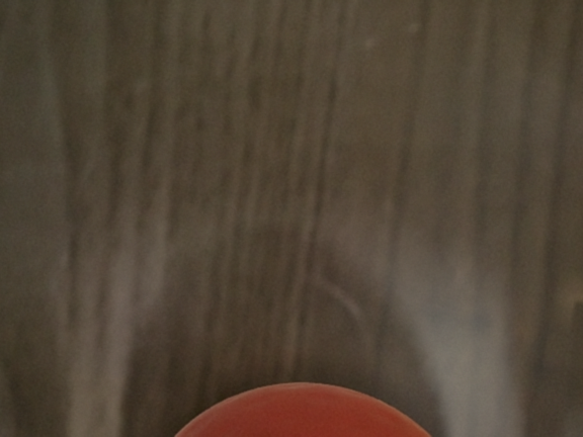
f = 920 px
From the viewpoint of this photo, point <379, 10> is 0.167 m away.
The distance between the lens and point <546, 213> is 0.169 m.
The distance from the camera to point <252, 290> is 0.170 m.
